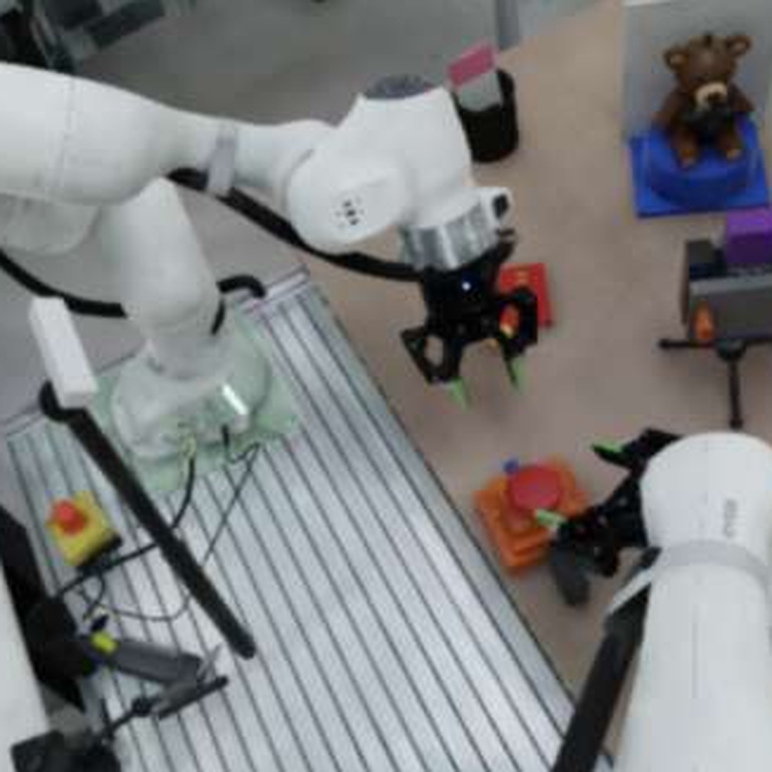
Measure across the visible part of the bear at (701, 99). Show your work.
True size ≈ 9.1 cm
Edge pixels: (663, 102), (745, 97)
Size in the image = √((745 − 663)² + (102 − 97)²) = 82 px
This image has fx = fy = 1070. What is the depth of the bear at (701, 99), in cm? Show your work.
Distance = focal length × true size ÷ size in the image = 1070 × 9.1 ÷ 82 = 118.7 cm
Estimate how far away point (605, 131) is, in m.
1.423
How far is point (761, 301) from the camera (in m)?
1.035
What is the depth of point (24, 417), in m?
1.596
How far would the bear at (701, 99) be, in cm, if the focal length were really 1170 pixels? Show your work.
Distance = focal length × true size ÷ size in the image = 1170 × 9.1 ÷ 82 = 129.8 cm
